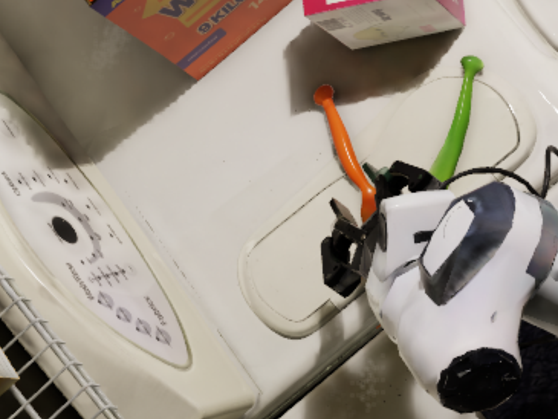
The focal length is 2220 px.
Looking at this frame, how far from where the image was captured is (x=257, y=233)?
7.240 feet

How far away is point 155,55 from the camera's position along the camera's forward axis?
2275 mm

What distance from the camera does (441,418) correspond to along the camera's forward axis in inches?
83.92

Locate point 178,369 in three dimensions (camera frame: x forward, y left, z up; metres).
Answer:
(2.137, 0.097, -0.153)

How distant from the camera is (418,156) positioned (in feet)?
7.095

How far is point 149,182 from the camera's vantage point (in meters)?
2.255

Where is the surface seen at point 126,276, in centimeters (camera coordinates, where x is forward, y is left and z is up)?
(218.4, 14.9, -6.5)

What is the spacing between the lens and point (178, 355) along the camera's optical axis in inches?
84.66

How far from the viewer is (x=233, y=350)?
2.200 meters

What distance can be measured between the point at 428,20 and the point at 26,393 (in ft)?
3.552

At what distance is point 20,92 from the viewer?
2.283 meters

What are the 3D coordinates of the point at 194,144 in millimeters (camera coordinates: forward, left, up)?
(2247, 84, 65)

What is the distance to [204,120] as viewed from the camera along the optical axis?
2248 mm
